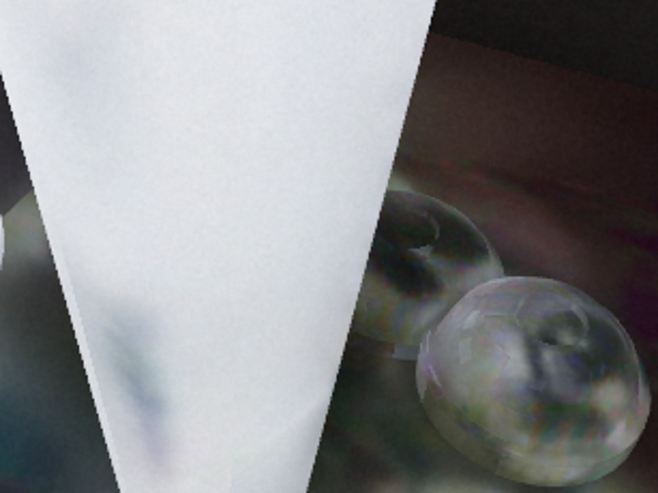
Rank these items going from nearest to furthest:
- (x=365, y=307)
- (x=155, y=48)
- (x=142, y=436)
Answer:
(x=155, y=48) → (x=142, y=436) → (x=365, y=307)

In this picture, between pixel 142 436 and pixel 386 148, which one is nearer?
pixel 386 148

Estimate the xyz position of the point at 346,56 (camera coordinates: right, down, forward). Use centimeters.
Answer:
(0.3, -3.3, 15.5)

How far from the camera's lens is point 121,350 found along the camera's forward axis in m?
0.215

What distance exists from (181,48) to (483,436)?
22.7 centimetres

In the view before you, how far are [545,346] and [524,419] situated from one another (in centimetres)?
2.7

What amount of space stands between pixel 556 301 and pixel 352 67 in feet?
0.712

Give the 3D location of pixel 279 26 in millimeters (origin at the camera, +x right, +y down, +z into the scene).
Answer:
(-8, -35, 144)

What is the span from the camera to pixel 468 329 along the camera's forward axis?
344mm

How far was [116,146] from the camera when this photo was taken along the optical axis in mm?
163

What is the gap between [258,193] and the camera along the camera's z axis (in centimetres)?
17.1

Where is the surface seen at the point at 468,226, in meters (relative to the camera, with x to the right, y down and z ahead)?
(0.061, -0.009, 0.398)

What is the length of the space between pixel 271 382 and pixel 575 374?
14.5 centimetres

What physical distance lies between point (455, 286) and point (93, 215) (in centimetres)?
21.6

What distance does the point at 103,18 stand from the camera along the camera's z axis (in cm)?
14.2

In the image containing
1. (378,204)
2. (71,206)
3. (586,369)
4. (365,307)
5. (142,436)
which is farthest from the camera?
(365,307)

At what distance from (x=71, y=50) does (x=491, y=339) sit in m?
0.222

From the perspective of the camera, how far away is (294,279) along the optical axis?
0.196m

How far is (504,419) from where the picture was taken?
0.328 metres

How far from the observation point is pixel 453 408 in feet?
1.114

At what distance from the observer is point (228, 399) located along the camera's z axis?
8.77 inches

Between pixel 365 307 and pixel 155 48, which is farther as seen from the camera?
pixel 365 307
